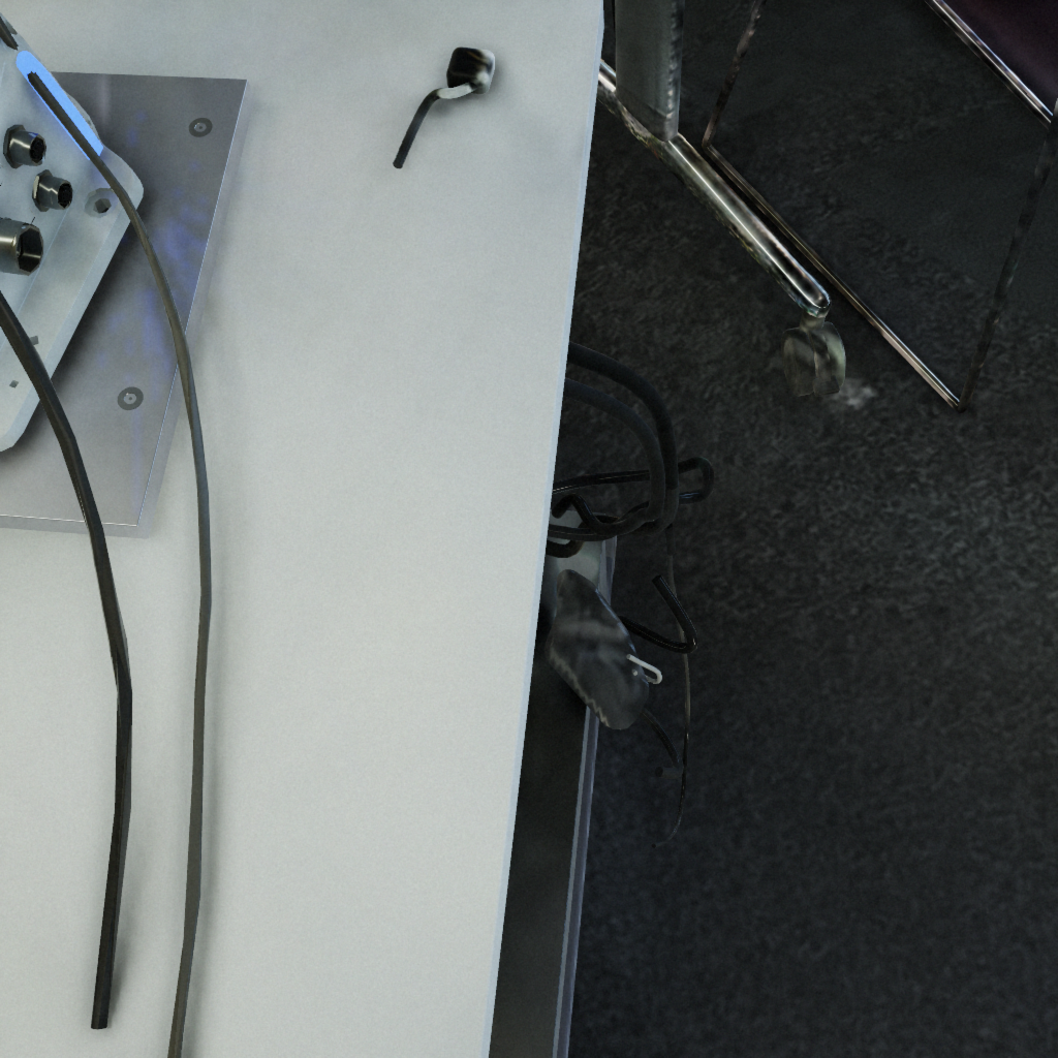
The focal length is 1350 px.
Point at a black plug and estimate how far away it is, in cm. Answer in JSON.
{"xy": [464, 65], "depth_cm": 67.5}
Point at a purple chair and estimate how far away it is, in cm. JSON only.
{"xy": [994, 31], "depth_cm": 110.9}
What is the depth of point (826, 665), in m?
1.333
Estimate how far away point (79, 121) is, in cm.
61.9
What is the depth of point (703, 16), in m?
1.668
